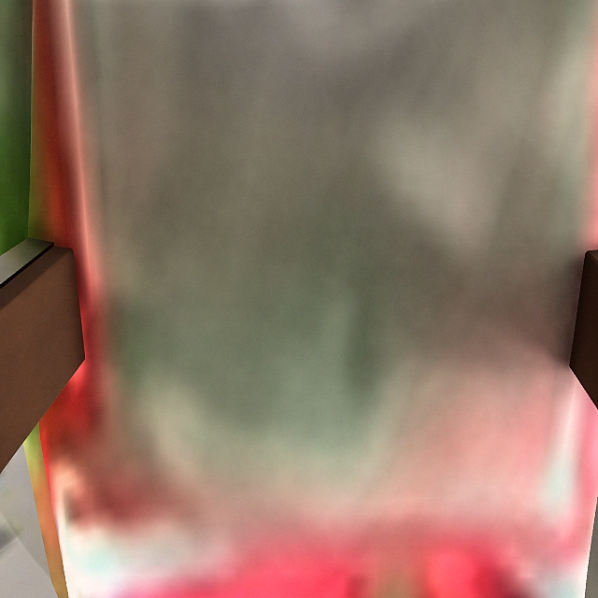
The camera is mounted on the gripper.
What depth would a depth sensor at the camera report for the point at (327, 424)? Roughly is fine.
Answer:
3 inches
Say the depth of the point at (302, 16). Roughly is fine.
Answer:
2 inches
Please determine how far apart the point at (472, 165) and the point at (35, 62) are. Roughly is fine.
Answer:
2 inches
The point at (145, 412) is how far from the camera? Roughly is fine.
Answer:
3 inches
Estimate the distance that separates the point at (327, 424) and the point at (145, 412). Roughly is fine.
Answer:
1 inch
